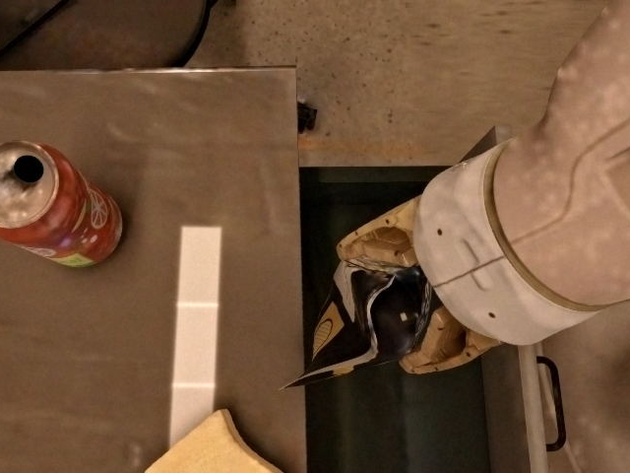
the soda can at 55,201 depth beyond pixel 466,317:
6.1 cm
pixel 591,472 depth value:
106.7 cm
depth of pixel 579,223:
18.6 cm
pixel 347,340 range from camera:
37.1 cm
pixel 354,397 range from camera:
63.8 cm
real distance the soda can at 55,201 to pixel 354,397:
43.6 cm
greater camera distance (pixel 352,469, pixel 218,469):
pixel 352,469
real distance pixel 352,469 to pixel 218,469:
29.1 cm
